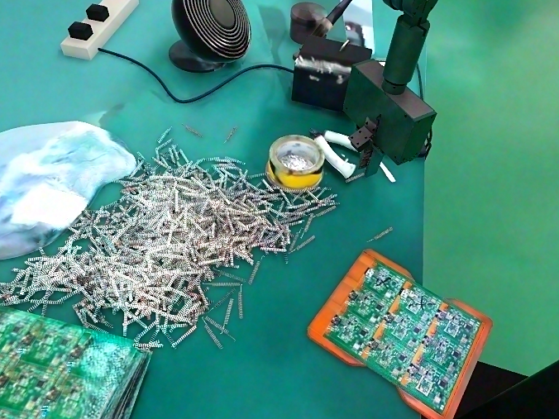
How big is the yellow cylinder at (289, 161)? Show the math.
Actual size ≈ 9.3 cm
Endpoints: (268, 160), (323, 164)
Size in pixels = √((323 − 268)² + (164 − 160)²) = 55 px
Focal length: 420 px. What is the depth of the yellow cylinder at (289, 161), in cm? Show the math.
Depth = focal length × actual size ÷ size in pixels = 420 × 9.3 ÷ 55 = 71.0 cm
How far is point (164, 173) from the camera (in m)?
0.726
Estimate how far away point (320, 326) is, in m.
0.598
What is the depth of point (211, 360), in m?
0.563
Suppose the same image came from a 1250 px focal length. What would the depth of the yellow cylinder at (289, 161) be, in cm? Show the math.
Depth = focal length × actual size ÷ size in pixels = 1250 × 9.3 ÷ 55 = 211.4 cm
